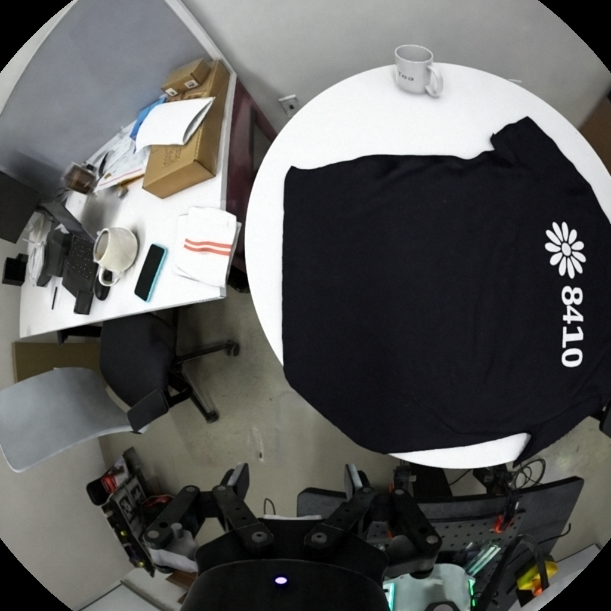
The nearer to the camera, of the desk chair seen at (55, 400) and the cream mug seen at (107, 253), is the cream mug.
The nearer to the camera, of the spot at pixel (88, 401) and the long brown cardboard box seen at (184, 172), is the long brown cardboard box seen at (184, 172).
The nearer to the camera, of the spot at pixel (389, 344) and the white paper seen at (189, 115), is the spot at pixel (389, 344).
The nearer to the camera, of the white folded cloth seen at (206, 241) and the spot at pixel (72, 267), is the white folded cloth seen at (206, 241).
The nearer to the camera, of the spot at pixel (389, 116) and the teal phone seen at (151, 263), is the spot at pixel (389, 116).
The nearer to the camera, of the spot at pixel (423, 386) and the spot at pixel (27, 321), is the spot at pixel (423, 386).
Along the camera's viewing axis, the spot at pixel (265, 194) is 50.1 cm out.
